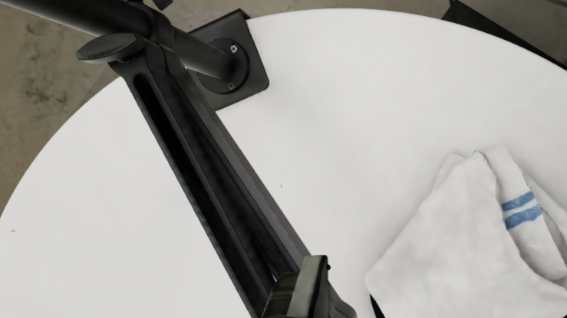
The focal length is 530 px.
sideways offset the white cloth at pixel (481, 275) vs gripper
A rough figure will do. Answer: 7 cm right.
Forward gap along the tool axis between gripper tips and the white cloth at pixel (481, 275)? A rough figure will do. Answer: 28 cm.
Would the jaws have to travel up or down in the wrist-cam image to be aimed directly at the white cloth at pixel (481, 275)? Answer: Down.
